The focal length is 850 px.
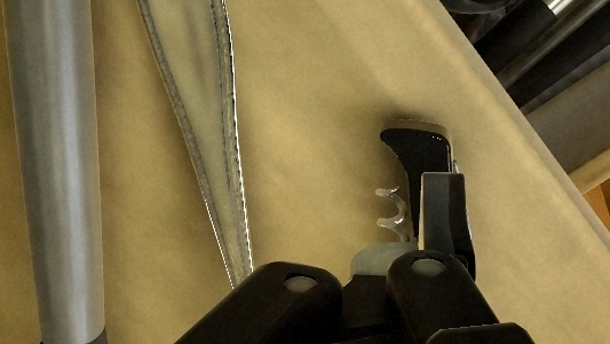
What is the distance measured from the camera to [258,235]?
257mm

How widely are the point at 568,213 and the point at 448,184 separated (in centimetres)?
9.2

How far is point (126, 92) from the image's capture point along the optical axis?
0.811 feet

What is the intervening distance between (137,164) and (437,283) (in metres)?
0.155

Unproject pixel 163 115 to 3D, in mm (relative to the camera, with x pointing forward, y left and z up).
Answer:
(248, 40, 16)

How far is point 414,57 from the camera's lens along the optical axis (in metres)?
0.226

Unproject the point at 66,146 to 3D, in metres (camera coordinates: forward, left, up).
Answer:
(0.229, 0.062, 0.007)

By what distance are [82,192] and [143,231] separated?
0.110ft

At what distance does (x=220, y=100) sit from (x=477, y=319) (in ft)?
0.466

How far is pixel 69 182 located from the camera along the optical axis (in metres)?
0.232

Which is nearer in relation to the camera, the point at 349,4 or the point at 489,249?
the point at 349,4

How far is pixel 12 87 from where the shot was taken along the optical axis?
0.744 feet

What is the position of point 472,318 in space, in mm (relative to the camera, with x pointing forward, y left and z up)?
(110, -22, -19)

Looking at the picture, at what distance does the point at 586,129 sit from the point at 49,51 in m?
0.228

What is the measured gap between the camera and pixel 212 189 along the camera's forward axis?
24.6cm

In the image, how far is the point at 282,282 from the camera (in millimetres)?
120

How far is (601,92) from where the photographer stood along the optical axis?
1.229 ft

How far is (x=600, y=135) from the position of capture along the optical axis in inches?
13.27

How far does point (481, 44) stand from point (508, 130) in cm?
13.8
